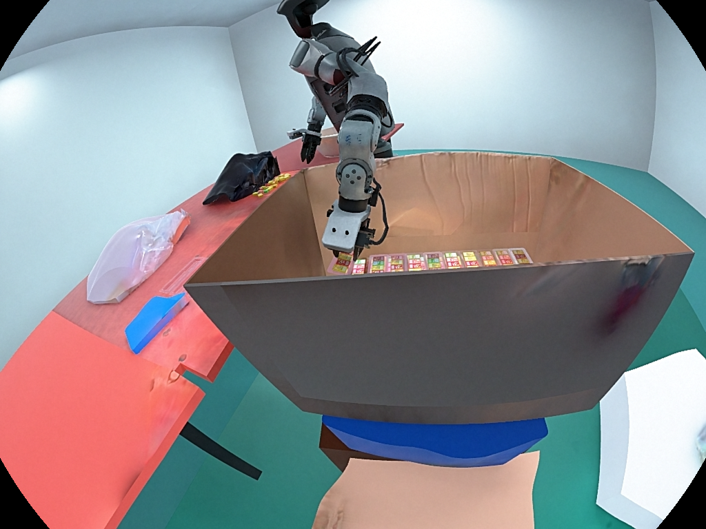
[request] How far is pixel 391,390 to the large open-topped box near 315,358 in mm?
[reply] Estimated: 103 mm.
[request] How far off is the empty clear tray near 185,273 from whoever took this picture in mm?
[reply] Estimated at 580 mm.
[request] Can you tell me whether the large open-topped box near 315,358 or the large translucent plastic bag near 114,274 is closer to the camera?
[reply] The large open-topped box is closer to the camera.
